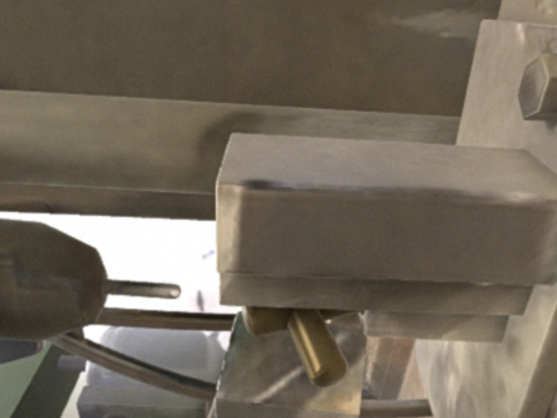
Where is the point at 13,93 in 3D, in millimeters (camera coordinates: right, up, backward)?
(-124, 54, -238)

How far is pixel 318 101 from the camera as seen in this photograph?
31.2 cm

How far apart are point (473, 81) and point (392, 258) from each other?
4.10 inches

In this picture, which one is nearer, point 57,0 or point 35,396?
point 57,0

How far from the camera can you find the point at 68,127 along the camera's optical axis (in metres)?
0.228

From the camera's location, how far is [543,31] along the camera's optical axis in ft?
0.444

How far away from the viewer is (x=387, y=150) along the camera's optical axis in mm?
132

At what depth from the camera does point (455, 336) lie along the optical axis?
0.468 ft

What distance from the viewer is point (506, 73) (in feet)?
0.516

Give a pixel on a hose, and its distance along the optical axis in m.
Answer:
[202,390], 0.286 m

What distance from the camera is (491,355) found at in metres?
0.149

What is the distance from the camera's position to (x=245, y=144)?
0.427 ft

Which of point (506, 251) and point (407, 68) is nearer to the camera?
point (506, 251)

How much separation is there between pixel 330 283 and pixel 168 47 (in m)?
0.222

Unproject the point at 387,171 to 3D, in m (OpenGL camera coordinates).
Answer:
(0.026, 0.009, -0.117)

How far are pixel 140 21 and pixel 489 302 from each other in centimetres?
25.1

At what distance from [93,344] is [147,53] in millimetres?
175

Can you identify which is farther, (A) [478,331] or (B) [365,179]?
(A) [478,331]
